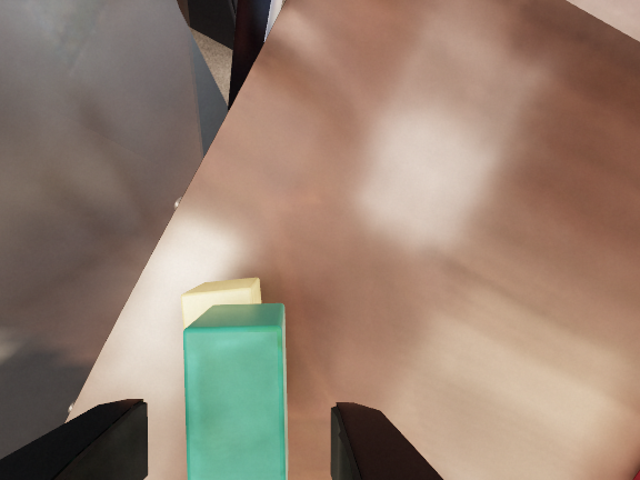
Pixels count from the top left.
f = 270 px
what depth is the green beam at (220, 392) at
76 mm
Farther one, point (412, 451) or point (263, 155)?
Point (263, 155)
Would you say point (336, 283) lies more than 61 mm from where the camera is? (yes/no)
Yes
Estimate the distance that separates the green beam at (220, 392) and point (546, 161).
178 mm
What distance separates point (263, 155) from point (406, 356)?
123 mm
